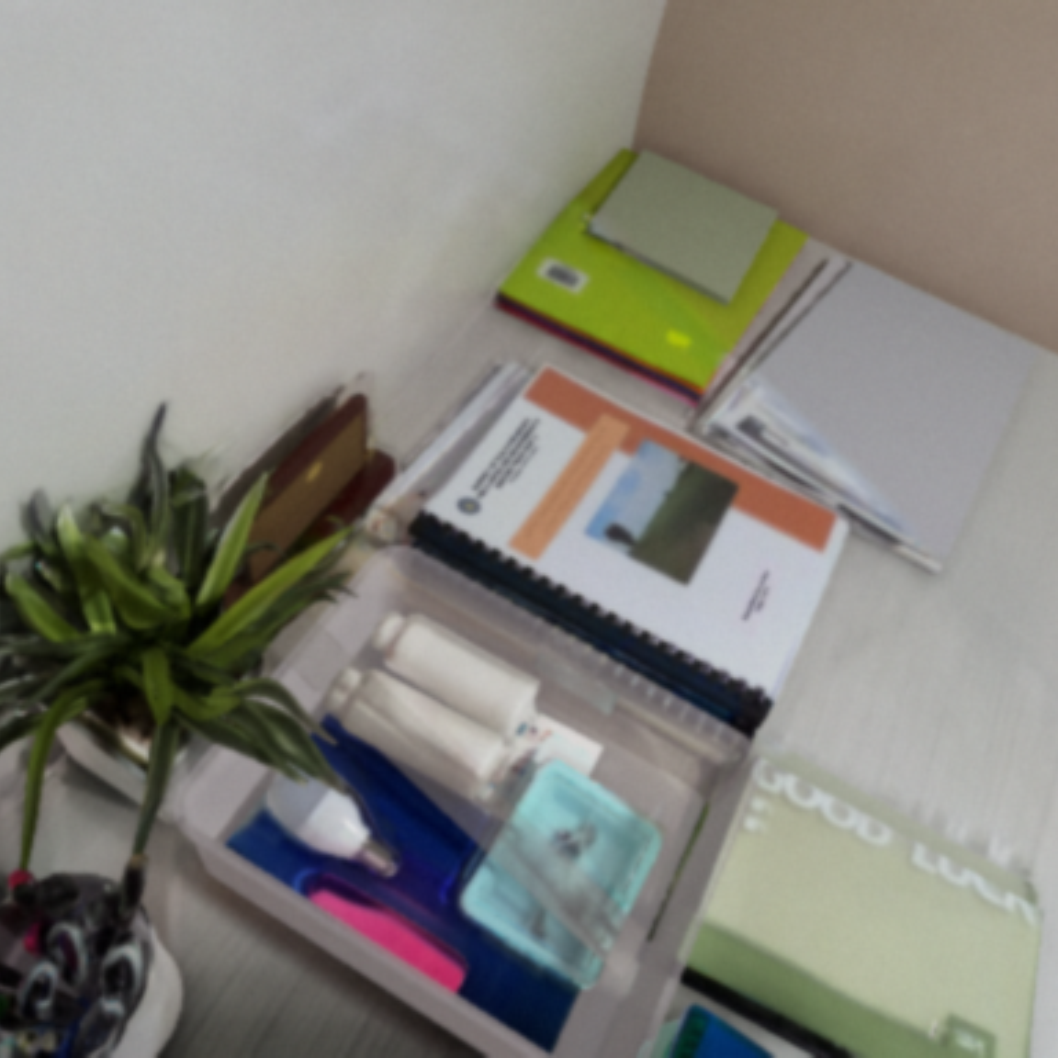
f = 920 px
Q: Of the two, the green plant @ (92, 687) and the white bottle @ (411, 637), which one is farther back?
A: The white bottle
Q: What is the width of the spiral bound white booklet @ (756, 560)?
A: 304mm
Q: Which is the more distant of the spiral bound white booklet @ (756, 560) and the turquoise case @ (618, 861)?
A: The spiral bound white booklet
